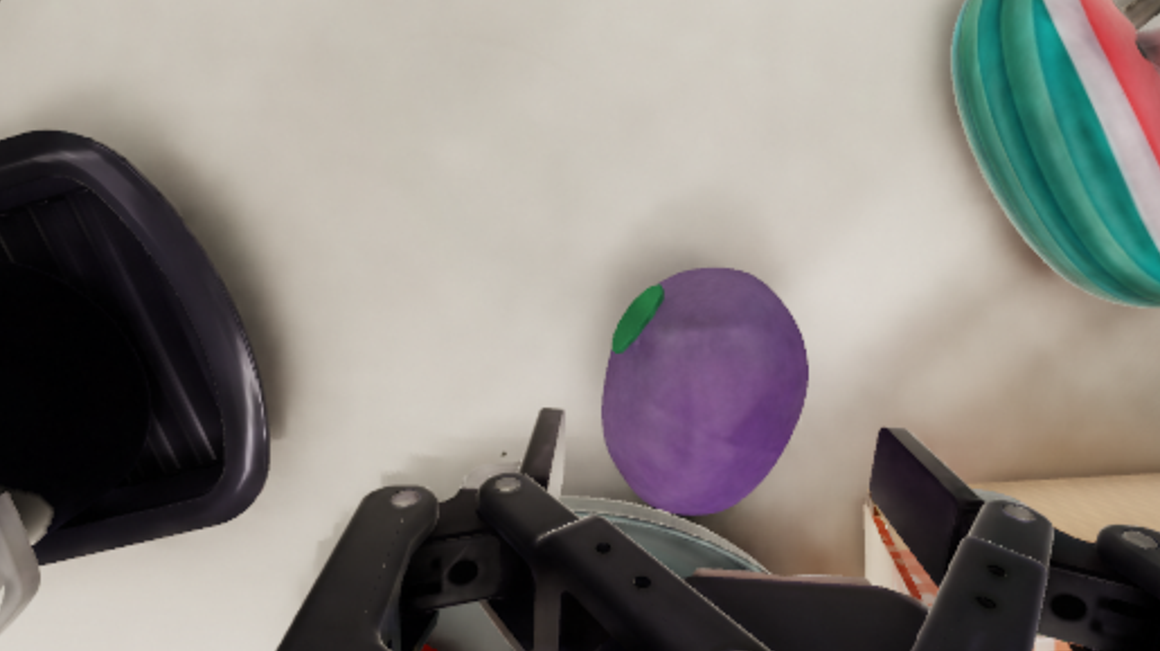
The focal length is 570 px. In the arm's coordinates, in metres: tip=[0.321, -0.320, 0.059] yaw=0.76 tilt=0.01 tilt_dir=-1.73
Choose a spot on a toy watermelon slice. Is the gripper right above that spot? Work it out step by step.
Toy watermelon slice: pixel (1100, 140)
Spot straight below the gripper: (688, 357)
Gap right in the picture ≈ 0.102 m
Gap up in the picture ≈ 0.089 m
Picture right, in the arm's axes = (cos(yaw), sin(yaw)) = (cos(0.76), sin(0.76)) = (0.725, 0.689)
Picture up, in the arm's axes = (-sin(yaw), cos(yaw)) = (-0.689, 0.725)
Move = gap right × picture right + gap up × picture up = 0.102 × (0.725, 0.689) + 0.089 × (-0.689, 0.725) = (0.013, 0.135) m
Target = tip + move = (0.321, -0.320) + (0.013, 0.135) = (0.334, -0.185) m
Length of the move = √(0.013² + 0.135²) = 0.136 m
Lined up (within 0.02 m)? 0.136 ≥ 0.02, so no
